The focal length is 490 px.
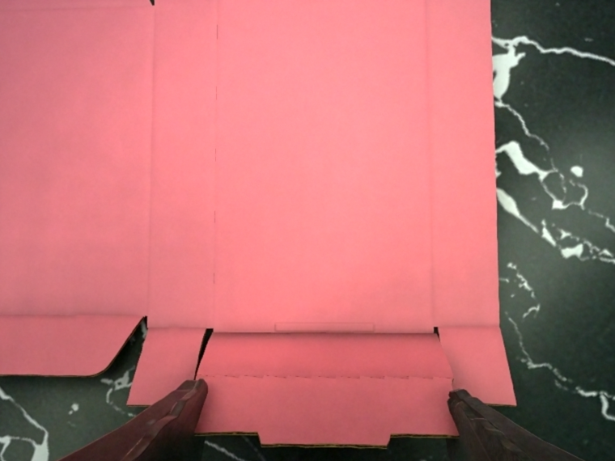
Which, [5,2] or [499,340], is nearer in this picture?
[499,340]

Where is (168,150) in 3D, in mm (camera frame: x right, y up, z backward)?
(-51, 29, -180)

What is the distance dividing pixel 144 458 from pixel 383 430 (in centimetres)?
6.3

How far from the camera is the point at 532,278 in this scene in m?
0.174

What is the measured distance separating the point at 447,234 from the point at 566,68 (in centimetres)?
7.5

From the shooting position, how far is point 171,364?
16.5 cm

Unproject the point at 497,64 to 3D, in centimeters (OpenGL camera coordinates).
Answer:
(6.9, 6.1, -18.0)

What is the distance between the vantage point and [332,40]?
18.1 cm

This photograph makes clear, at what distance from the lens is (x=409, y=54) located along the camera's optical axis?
0.180 meters

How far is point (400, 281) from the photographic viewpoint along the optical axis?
0.173m

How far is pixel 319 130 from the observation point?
0.178 meters

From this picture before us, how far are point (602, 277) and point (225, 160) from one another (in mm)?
140

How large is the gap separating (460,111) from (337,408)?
111 mm

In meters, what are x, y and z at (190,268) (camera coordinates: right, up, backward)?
(-0.042, -0.013, -0.176)

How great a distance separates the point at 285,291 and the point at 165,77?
90 millimetres

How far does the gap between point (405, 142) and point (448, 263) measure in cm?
4.6

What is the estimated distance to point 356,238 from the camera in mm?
175

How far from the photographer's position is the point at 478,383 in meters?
0.157

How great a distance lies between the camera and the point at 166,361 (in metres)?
0.166
